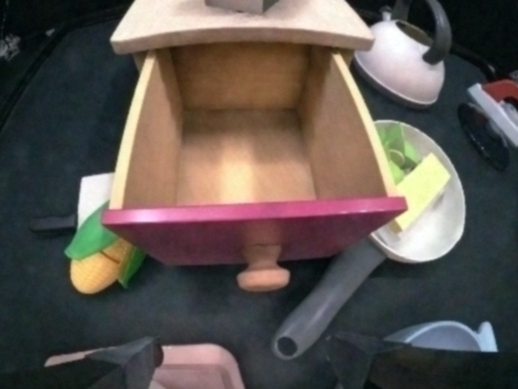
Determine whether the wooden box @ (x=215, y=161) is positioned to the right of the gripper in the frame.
no

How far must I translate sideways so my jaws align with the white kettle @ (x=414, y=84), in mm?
For the white kettle @ (x=414, y=84): 189 millimeters to the right.

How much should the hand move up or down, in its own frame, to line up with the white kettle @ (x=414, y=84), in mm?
The gripper's vertical error to the white kettle @ (x=414, y=84), expressed in its own frame, is 161 millimeters up.

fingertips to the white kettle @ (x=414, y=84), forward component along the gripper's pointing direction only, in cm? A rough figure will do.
Estimated 14 centimeters.

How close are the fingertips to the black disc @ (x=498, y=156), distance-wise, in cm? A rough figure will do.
That's about 37 centimeters.

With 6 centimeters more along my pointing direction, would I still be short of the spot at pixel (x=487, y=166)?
yes

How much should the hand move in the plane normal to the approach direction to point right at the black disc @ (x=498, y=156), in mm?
In the tool frame, pointing the fingers straight at the black disc @ (x=498, y=156) calls for a shift of 339 millimeters to the right and 98 millimeters up.

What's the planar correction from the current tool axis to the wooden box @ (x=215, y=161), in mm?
Aligning the claw with the wooden box @ (x=215, y=161) in the gripper's frame takes 16 millimeters to the left and 69 millimeters up.

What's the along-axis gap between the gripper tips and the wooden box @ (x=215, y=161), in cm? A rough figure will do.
Close to 11 centimeters.

